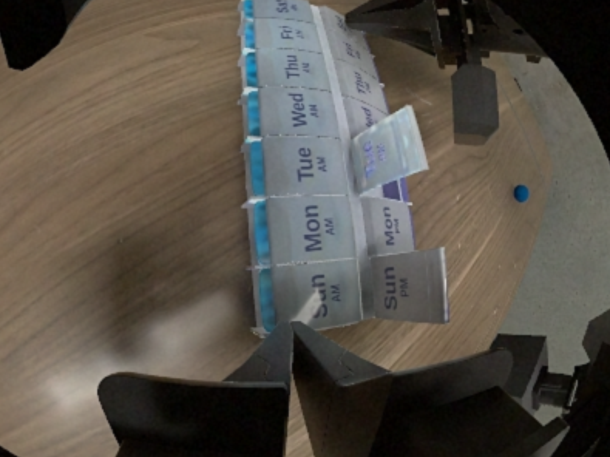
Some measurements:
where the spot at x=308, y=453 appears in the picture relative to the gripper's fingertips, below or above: below
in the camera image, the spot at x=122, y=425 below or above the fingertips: below
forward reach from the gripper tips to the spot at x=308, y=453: 14 mm
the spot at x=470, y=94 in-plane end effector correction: 97 mm to the right, 110 mm up
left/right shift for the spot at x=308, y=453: 15 mm to the right
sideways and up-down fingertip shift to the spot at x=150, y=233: 65 mm to the left, 36 mm up
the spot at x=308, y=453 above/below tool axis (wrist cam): 101 mm down
